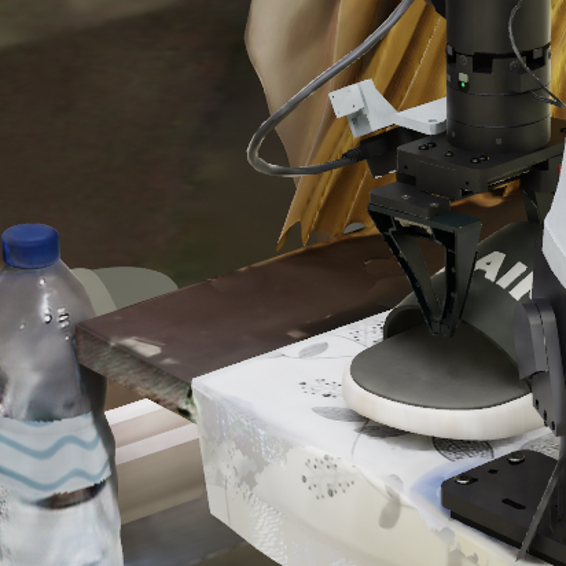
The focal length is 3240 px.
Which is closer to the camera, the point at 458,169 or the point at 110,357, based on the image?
the point at 458,169

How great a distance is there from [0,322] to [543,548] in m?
0.459

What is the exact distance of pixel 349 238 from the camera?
2085mm

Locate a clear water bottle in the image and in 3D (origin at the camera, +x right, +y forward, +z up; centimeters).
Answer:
(66, 465), at (-13.3, 198.9, -11.2)

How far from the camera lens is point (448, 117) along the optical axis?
1.779 meters

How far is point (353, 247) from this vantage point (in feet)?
6.788

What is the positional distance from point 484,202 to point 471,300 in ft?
1.132

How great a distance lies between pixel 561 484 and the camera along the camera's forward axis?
1.629 m

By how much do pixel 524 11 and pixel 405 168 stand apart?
4.31 inches

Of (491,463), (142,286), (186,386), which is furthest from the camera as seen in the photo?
(142,286)

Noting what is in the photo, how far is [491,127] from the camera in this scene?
1759 mm

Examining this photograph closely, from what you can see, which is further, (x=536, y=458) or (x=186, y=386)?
(x=186, y=386)

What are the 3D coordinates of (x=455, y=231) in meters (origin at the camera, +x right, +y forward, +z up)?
(0.092, 1.730, 0.028)

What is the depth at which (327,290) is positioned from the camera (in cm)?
200.3

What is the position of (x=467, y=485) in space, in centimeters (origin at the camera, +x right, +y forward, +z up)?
(9.7, 169.2, -10.6)

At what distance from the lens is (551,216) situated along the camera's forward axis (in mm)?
1602

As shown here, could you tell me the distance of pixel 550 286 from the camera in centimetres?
160.8

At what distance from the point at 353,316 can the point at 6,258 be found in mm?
213
